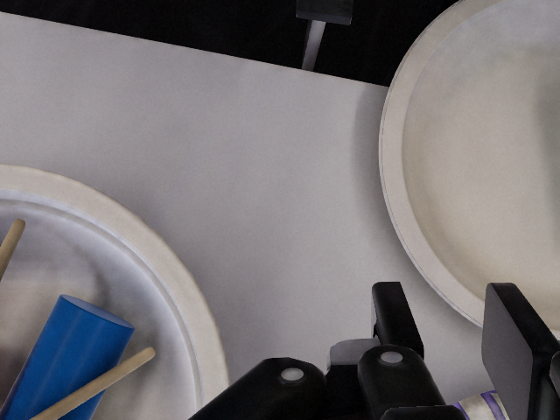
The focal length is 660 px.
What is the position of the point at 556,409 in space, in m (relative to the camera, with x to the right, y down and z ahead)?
(0.051, 0.036, 0.121)

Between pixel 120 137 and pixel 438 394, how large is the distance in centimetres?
19.2

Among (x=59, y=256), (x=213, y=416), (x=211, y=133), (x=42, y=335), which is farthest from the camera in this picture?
(x=211, y=133)

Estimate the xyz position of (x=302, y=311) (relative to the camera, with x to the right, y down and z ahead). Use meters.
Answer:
(0.009, 0.040, 0.261)

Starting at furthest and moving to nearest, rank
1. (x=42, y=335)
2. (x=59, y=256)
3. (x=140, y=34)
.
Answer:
(x=140, y=34)
(x=59, y=256)
(x=42, y=335)

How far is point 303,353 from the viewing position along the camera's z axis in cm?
25.9

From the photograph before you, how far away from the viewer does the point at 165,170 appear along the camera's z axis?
0.876 feet

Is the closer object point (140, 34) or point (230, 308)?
point (230, 308)

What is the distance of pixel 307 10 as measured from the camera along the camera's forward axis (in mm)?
208

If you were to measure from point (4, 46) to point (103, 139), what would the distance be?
5.7 cm

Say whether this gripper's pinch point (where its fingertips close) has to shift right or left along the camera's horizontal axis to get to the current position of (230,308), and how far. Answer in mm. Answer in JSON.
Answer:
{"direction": "left", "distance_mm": 59}

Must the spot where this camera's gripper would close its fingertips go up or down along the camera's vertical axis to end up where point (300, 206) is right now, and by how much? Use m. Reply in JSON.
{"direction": "up", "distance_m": 0.028}

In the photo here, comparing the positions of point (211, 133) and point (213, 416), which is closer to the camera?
point (213, 416)

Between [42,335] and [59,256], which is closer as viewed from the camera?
[42,335]

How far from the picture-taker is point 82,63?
0.27 m

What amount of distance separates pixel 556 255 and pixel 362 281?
0.08m

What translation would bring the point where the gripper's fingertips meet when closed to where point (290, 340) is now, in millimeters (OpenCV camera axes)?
(-36, 25, 92)

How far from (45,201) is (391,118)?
0.426ft

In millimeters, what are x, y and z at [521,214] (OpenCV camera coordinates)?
(97, 2, 266)

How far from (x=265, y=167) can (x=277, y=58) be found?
2.692 ft

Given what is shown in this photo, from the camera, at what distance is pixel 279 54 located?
1058 mm

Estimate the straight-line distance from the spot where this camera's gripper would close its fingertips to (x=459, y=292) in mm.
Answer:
84

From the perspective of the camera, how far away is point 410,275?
0.26 m

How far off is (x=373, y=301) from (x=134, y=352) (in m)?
0.12

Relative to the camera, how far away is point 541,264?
0.865 feet

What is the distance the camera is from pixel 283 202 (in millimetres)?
266

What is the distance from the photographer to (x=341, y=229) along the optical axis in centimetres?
26.6
